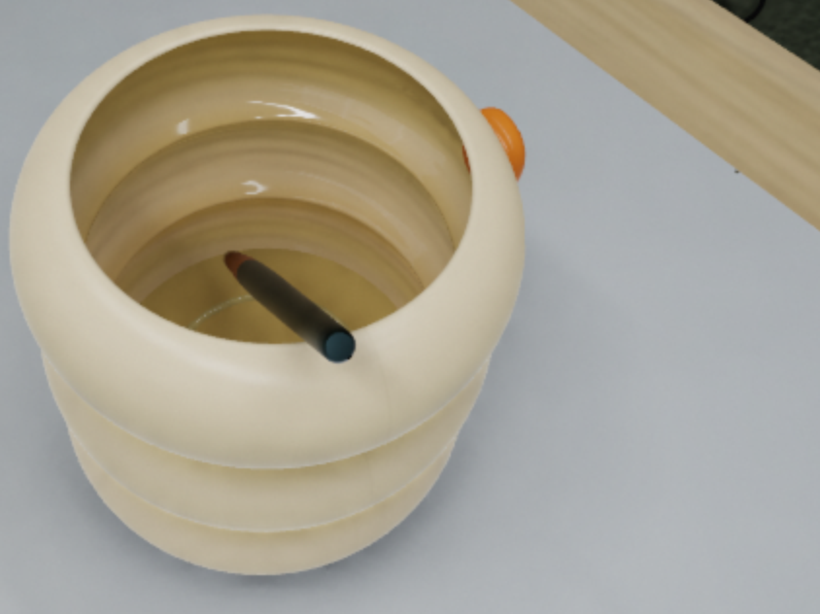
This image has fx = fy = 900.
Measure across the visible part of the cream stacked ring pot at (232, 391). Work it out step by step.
Actual span ≈ 12.7 cm
Edge pixels: (145, 539), (353, 27)
Span in the image = sqrt((353 - 145)^2 + (539 - 27)^2) = 553 px
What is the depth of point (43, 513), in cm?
22.5
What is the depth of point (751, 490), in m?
0.243
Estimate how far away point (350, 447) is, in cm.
15.8
